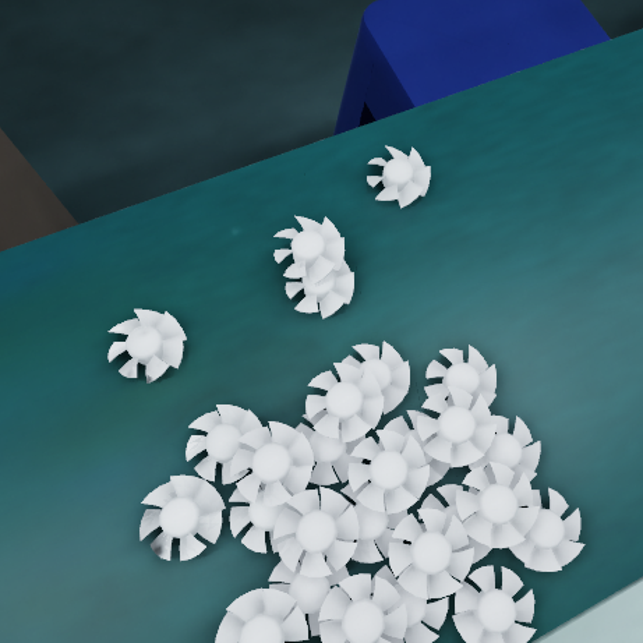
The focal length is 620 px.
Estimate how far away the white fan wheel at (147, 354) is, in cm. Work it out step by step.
Physical span ≈ 4.6 cm
Edge pixels: (147, 309), (147, 383)
Span in pixels = 383 - 309 = 74 px
Distance = focal length × physical span / span in pixels = 620 × 4.6 / 74 = 38.5 cm
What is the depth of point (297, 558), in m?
0.318
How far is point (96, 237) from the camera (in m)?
0.412
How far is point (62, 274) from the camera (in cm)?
40.0
